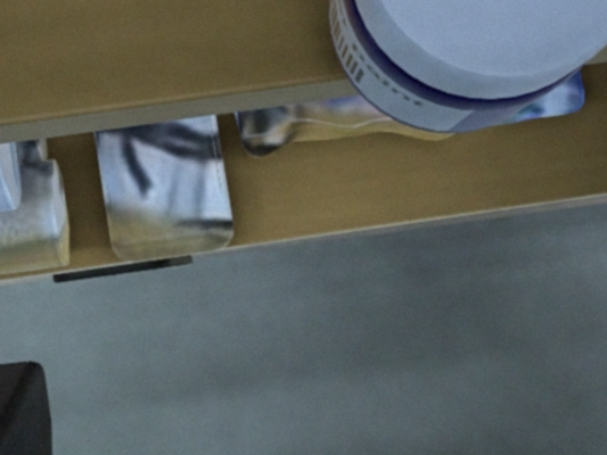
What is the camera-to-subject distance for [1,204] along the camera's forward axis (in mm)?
513

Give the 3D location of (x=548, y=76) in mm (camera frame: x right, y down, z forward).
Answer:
(39, -24, 186)

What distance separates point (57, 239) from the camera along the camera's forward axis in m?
0.55

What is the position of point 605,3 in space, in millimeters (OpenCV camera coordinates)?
(47, -35, 185)

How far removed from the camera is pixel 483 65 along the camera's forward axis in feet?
0.60

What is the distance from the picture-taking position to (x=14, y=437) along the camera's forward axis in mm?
89

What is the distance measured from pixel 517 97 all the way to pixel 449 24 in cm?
2.3

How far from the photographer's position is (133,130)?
57.9 cm

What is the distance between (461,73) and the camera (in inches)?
7.27

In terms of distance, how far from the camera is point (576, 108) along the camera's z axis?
59.7cm

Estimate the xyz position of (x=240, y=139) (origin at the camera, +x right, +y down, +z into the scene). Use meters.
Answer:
(-0.032, -0.045, 0.587)

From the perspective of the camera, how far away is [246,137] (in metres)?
0.58

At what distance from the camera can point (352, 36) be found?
207 mm
